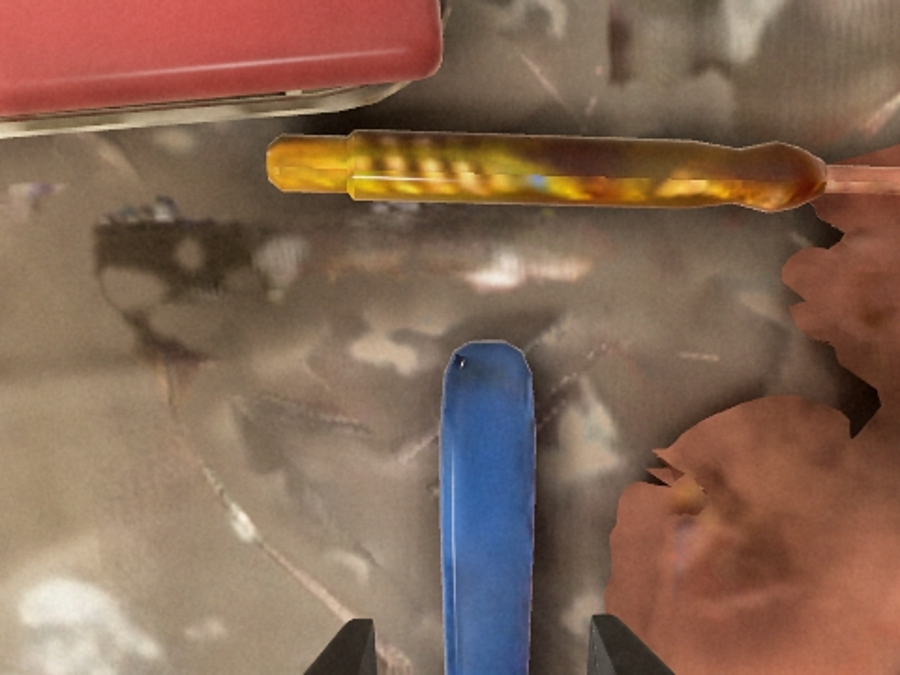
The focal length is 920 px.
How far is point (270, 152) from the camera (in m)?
0.137
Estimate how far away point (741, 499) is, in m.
0.153
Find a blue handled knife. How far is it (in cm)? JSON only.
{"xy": [482, 574], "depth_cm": 15.3}
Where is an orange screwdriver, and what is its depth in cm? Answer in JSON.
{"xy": [490, 175], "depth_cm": 13.9}
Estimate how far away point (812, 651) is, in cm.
14.4
